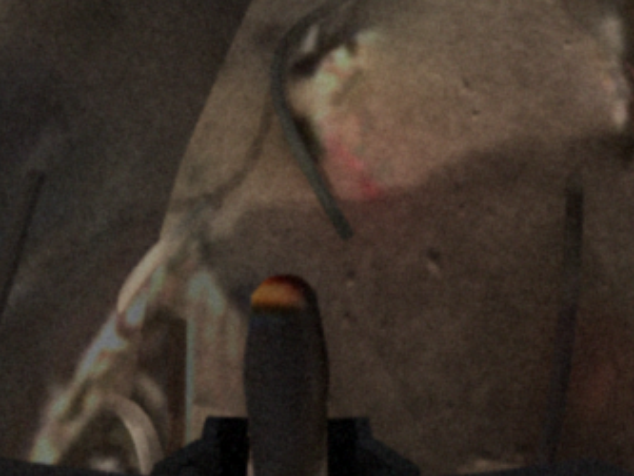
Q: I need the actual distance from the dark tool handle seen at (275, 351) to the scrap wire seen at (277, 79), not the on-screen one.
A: The actual distance between the dark tool handle seen at (275, 351) and the scrap wire seen at (277, 79) is close to 138 mm.
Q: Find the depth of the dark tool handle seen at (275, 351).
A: The distance between the camera and the dark tool handle seen at (275, 351) comes out to 169 mm.
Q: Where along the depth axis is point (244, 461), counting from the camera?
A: The estimated depth of point (244, 461) from the camera is 159 mm.
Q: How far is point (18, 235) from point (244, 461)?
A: A straight line from point (18, 235) to point (244, 461) would be 105 mm long.
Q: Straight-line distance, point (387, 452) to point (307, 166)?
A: The distance of point (387, 452) from point (307, 166) is about 124 mm.
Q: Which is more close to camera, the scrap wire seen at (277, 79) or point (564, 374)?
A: The nearer to the camera, of the scrap wire seen at (277, 79) and point (564, 374), is point (564, 374).
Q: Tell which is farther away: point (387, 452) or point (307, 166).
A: Of point (387, 452) and point (307, 166), the one farther from the camera is point (307, 166).
